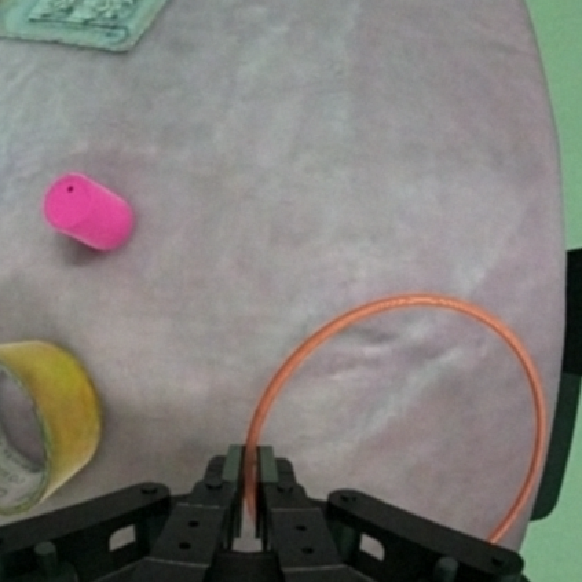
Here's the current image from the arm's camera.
For pixel (505,318) and the orange ring at (255,436), whose distance to the camera is larger?
A. the orange ring at (255,436)
B. pixel (505,318)

B

Can you tell if the pink cup at (65,205) is closer to the camera than pixel (59,145)?
A. No
B. Yes

B

Is pixel (40,180) in excess of 3 inches from the lens?
A. Yes
B. No

A

Guess how far pixel (174,157) is from the lens.
A. 15.7 inches
B. 30.5 inches
C. 8.1 inches
D. 4.2 inches

C

